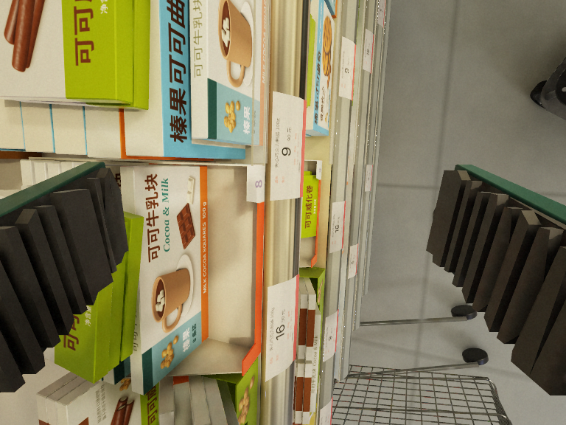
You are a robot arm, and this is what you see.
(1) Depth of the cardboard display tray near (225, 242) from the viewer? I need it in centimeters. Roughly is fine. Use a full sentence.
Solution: The cardboard display tray near (225, 242) has a depth from the camera of 27 centimeters.
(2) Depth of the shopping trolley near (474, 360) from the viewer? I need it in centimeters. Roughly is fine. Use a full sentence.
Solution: The shopping trolley near (474, 360) has a depth from the camera of 133 centimeters.
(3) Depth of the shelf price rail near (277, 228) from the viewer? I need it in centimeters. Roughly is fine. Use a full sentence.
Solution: The shelf price rail near (277, 228) has a depth from the camera of 26 centimeters.
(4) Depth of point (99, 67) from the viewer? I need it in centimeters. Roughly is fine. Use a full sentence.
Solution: Point (99, 67) has a depth from the camera of 15 centimeters.
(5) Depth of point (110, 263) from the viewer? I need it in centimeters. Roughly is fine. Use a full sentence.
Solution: Point (110, 263) has a depth from the camera of 7 centimeters.
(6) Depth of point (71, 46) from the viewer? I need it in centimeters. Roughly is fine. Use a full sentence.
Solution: Point (71, 46) has a depth from the camera of 15 centimeters.
